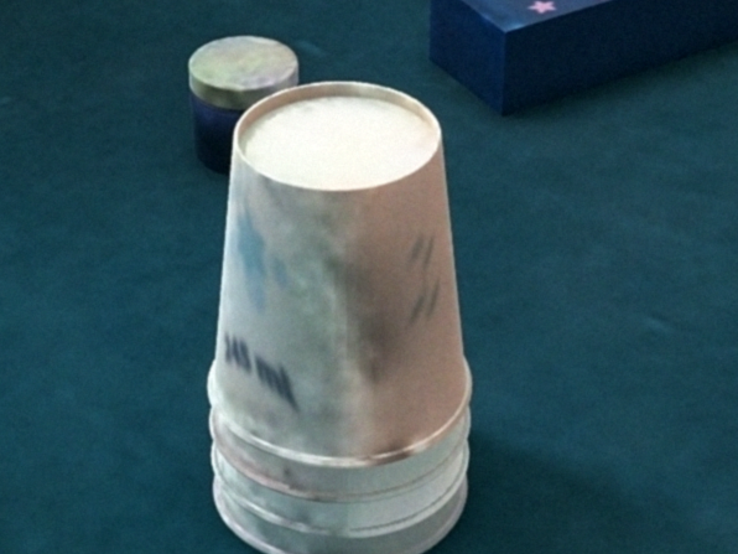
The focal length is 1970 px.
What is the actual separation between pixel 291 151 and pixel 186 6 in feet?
1.056

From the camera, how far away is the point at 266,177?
0.488m

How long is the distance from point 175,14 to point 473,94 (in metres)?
0.135

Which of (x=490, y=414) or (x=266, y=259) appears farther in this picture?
(x=490, y=414)

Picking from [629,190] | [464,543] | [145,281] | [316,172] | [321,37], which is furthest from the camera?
[321,37]

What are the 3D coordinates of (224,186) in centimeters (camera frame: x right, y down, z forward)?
(-5.1, -3.2, 70.3)

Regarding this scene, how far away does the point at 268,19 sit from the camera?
0.804 meters

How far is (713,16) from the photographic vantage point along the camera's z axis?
0.775 metres

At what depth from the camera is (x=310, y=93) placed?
525mm

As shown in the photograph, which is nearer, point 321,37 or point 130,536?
point 130,536

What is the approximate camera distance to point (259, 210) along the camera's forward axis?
0.494 meters

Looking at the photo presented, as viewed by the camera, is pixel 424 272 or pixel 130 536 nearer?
pixel 424 272

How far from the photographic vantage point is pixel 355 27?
0.798 meters

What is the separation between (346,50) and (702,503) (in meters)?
0.286

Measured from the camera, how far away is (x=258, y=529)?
1.804 feet

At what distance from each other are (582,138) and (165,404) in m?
0.210

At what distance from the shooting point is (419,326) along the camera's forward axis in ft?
1.677

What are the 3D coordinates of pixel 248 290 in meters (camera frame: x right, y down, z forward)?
(-0.031, 0.004, 0.509)

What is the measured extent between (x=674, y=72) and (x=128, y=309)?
0.252m

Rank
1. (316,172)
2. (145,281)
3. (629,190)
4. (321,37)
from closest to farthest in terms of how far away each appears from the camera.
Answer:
(316,172), (145,281), (629,190), (321,37)

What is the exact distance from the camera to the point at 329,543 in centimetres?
54.2

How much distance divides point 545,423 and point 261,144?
0.144 m

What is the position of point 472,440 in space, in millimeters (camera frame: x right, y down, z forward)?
(31, 49, 591)
